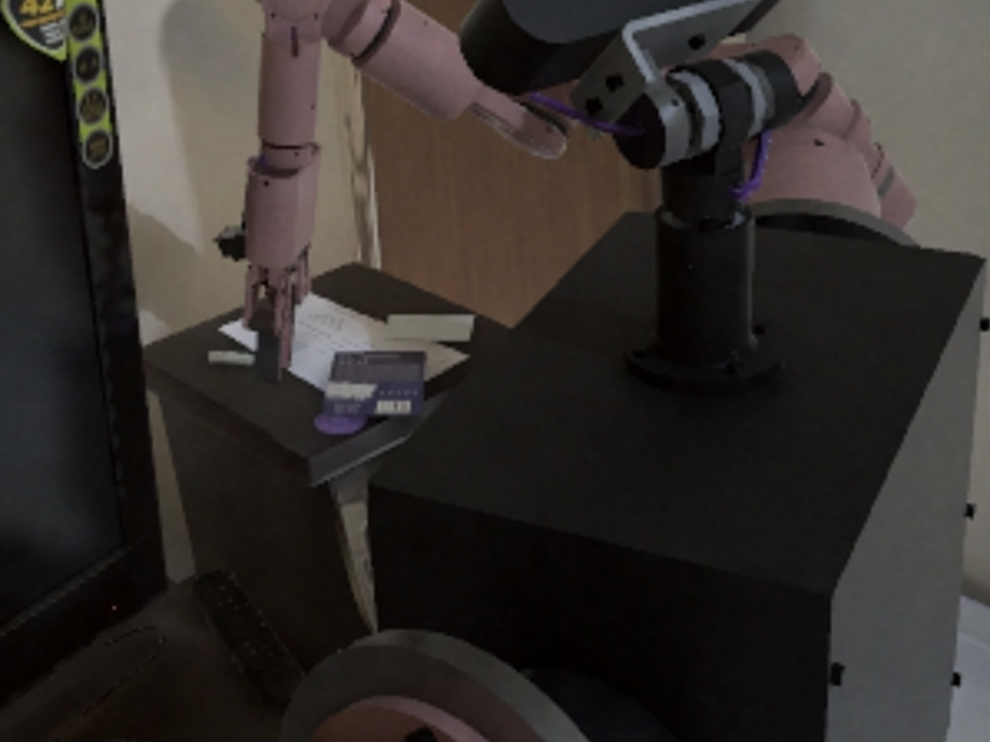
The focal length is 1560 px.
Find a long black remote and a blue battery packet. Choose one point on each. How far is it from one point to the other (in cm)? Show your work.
Long black remote: pixel (220, 601), depth ≈ 150.1 cm
Blue battery packet: pixel (392, 379), depth ≈ 140.6 cm
Offset across the image ≈ 27.3 cm
Depth offset = 150.1 - 140.6 = 9.5 cm
Total distance = sqrt(offset across the image^2 + depth offset^2) = sqrt(27.3^2 + 9.5^2) = 28.9 cm
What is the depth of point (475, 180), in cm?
280.8
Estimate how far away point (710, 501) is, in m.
0.57
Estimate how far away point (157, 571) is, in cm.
147.2
